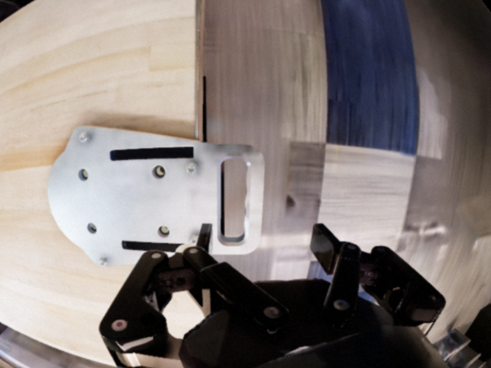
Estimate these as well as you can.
Prompt: Gripper-to-spot at pixel (41, 264) alignment offset, please. Report lengths in m. Reply in plain English.
Response: 0.356 m to the left and 0.128 m down to line up with the spot at pixel (41, 264).

Prompt: Give me the depth of the spot at pixel (111, 163). Report lengths in m. Reply in plain English.
Response: Maybe 0.232 m.

Prompt: The spot at pixel (6, 170) right of the gripper? True or false?
Response: false

Prompt: Is the spot at pixel (111, 163) rightward of where the gripper currently is? True or false?
Response: false

Prompt: How far from the camera would you say the spot at pixel (41, 264) is? Report lengths in m. Reply in plain English.
Response: The spot at pixel (41, 264) sits about 0.306 m away.

Prompt: As the gripper's camera sees it, which way, up or down, to aim at the spot at pixel (6, 170)? Reply in plain English.
Response: The gripper should go up.

